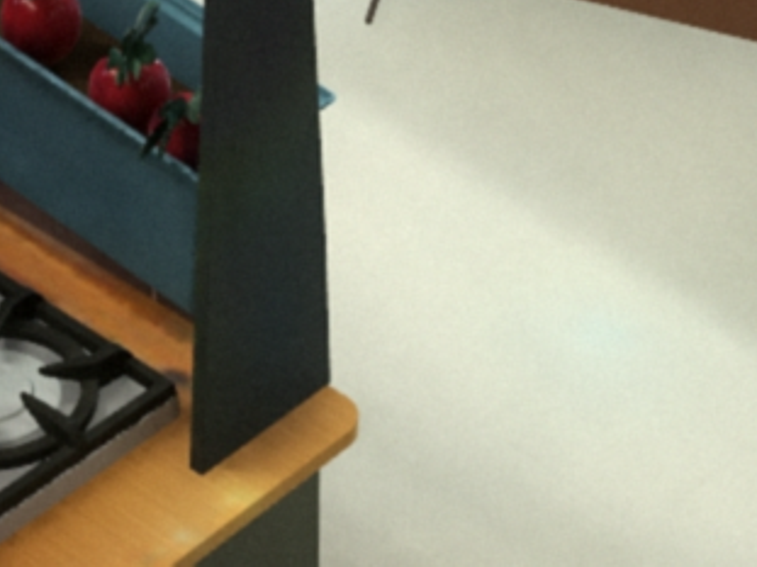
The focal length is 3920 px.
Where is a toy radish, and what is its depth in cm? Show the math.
Position in the image: (32, 15)
Edges: (3, 2), (80, 2)
Apparent size = 80 − 3 = 77 px
True size ≈ 4.1 cm
Distance = focal length × true size / apparent size = 3920 × 4.1 / 77 = 208.7 cm
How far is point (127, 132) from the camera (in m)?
2.03
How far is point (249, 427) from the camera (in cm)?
210.0
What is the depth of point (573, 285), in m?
3.12
